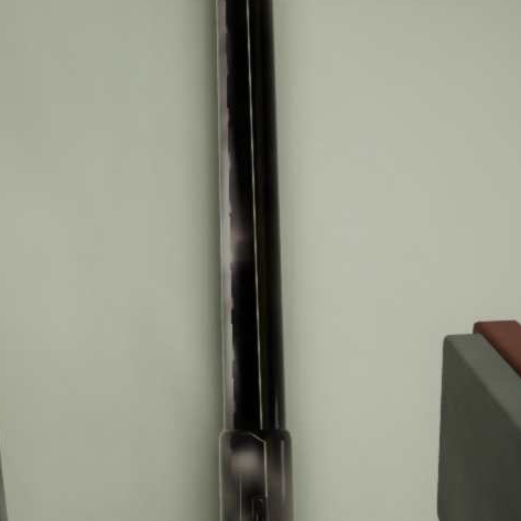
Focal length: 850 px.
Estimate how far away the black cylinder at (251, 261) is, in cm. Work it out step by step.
Real span ≈ 1.1 cm
Opposite edges: (221, 262), (281, 261)
Span in the image = √((281 − 221)² + (262 − 261)²) = 60 px
Depth = focal length × real span ÷ span in the image = 850 × 1.1 ÷ 60 = 15.6 cm
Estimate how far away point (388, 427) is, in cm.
15.5
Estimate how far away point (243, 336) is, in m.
0.15
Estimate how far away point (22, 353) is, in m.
0.16
